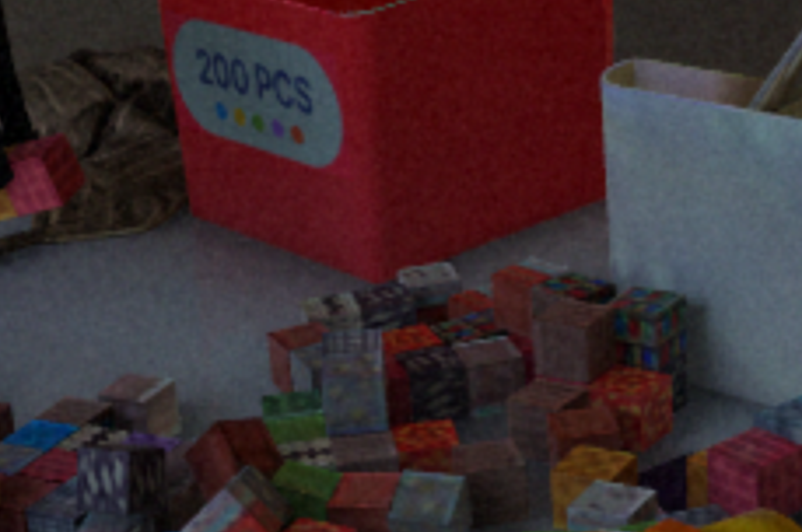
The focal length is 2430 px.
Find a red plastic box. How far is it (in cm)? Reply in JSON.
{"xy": [320, 64], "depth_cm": 93.3}
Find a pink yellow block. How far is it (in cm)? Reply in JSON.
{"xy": [43, 187], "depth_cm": 85.8}
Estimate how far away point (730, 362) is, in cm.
82.1
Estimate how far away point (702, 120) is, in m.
0.79
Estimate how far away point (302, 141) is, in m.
0.96
